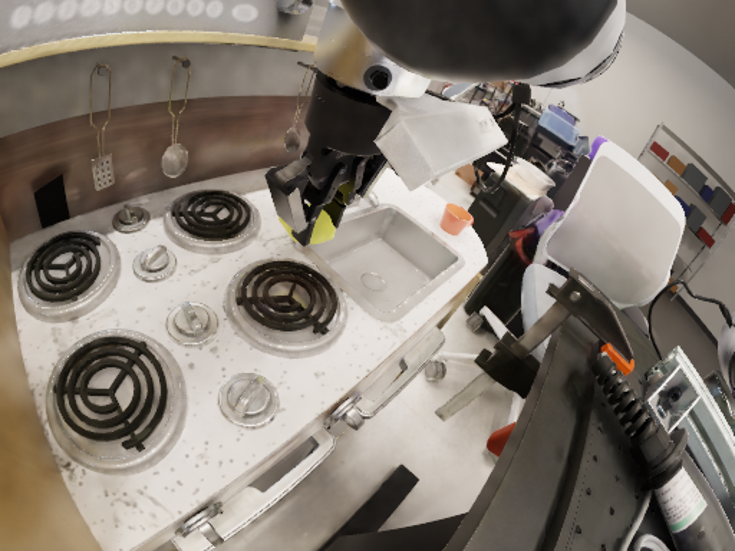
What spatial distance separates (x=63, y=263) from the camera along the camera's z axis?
253mm

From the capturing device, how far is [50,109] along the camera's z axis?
0.192 m

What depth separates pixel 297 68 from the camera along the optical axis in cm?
41.5

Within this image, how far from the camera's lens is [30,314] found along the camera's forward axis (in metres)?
0.202

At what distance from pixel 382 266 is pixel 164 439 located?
0.441 meters

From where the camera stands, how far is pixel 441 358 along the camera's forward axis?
1.003 meters

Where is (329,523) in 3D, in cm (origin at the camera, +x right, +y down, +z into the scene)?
(-9.0, 58.5, 61.8)

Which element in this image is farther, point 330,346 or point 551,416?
point 330,346

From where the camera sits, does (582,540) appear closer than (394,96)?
Yes

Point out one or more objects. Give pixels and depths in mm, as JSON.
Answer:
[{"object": "stove knob", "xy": [251, 396], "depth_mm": 241}, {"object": "hob knob", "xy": [195, 323], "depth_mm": 267}, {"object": "orange mug", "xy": [452, 218], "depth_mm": 571}, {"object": "hanging spatula", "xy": [95, 177], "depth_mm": 261}]

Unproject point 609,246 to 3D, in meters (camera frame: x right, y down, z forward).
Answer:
(0.773, -0.094, 0.850)

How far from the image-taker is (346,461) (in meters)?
0.755

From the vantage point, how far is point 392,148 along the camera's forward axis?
0.546 feet

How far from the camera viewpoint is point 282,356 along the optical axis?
0.297 m

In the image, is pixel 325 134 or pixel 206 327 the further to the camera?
pixel 206 327

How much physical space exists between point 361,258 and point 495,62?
0.497 m

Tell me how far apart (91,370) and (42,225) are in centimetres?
25.1

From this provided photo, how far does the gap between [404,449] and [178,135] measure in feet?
2.943
